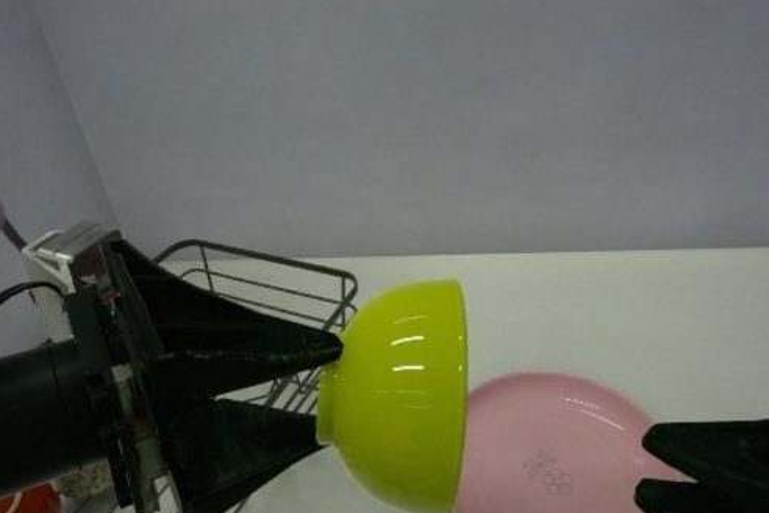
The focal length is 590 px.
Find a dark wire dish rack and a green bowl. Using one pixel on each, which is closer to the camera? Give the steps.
Dark wire dish rack: pixel (335, 272), depth ≈ 61.8 cm
Green bowl: pixel (413, 399), depth ≈ 23.2 cm
Depths: 23.2 < 61.8
Closer to the camera: green bowl
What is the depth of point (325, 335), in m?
0.27
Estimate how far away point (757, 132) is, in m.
0.67
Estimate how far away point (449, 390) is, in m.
0.23
